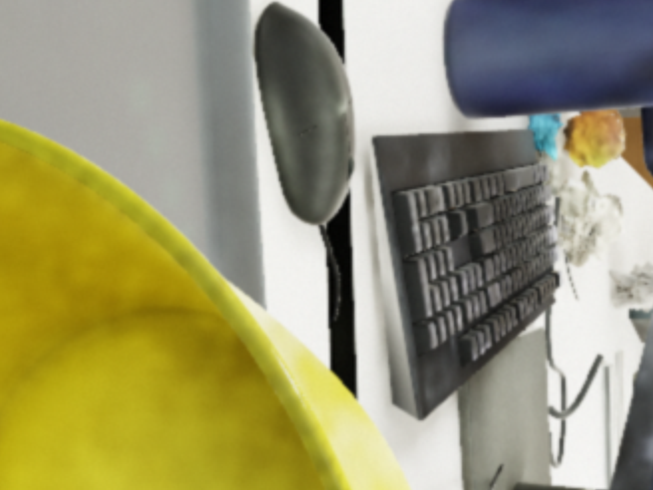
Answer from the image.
Prompt: The length of the black computer mouse @ [309, 74] is what? (in mm) Answer in a sentence.
Response: Measured along its longest side, the black computer mouse @ [309, 74] is about 104 mm.

Prompt: For my depth test, please say which of the crumpled whitish plastic bag and the dark blue tumbler @ [644, 30] is the farther object. Answer in a sentence.
Response: Ranking the crumpled whitish plastic bag and the dark blue tumbler @ [644, 30] by depth, the farther comes out as the crumpled whitish plastic bag.

Prompt: The black computer mouse @ [309, 74] or the black keyboard, farther from camera? Answer in a sentence.
Response: Seen from the camera, of the black computer mouse @ [309, 74] and the black keyboard the further one is the black keyboard.

